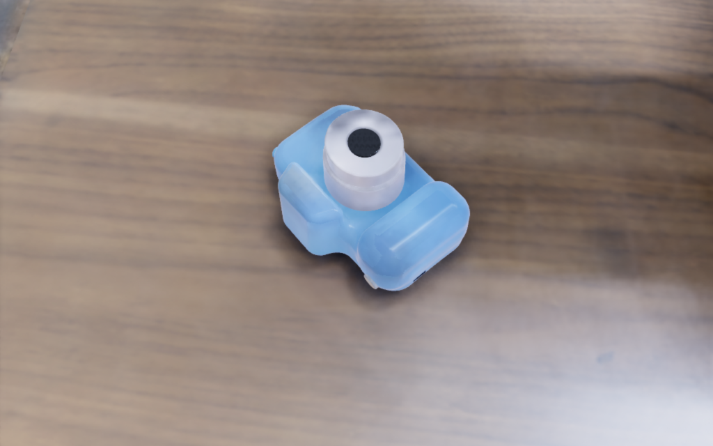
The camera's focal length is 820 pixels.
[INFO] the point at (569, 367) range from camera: 29.0 centimeters
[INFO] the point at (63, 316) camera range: 30.0 centimeters
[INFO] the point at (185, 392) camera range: 28.7 centimeters
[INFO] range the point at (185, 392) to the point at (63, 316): 5.6 centimeters
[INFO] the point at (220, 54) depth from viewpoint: 35.5 centimeters
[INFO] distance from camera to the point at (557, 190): 32.3 centimeters
